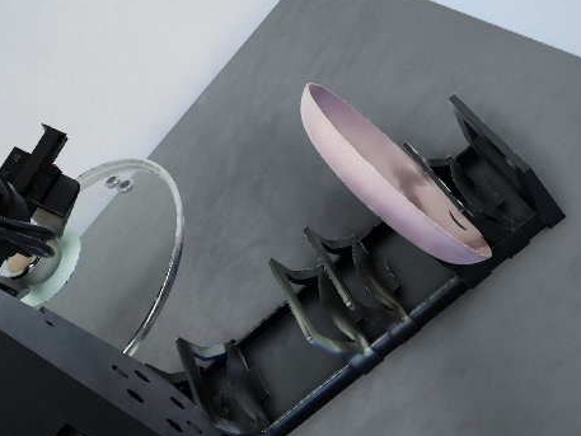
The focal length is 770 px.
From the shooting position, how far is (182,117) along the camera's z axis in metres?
1.045

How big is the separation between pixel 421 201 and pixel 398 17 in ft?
0.950

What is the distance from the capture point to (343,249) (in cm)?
70.5

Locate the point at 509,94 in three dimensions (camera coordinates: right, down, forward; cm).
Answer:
(20.6, -11.6, 72.1)

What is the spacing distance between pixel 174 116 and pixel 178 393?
0.832 metres

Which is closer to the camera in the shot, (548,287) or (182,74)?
(548,287)

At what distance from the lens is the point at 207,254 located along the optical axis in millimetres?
866

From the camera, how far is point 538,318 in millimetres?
590

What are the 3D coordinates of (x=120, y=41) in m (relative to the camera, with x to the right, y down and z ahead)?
(-0.213, -0.221, 0.962)

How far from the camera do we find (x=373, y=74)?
85.3 centimetres

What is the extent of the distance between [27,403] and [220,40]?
893 millimetres

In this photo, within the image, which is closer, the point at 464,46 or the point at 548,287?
the point at 548,287

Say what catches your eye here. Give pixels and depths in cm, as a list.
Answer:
- pink plate [378, 169]: 68.2 cm
- black plate rack [387, 276]: 68.1 cm

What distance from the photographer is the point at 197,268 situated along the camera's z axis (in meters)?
0.865

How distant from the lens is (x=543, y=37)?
53.09 inches

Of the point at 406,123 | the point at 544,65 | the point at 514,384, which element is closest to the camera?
the point at 514,384

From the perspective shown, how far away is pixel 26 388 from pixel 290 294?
0.477m

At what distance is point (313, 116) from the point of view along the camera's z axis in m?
0.549
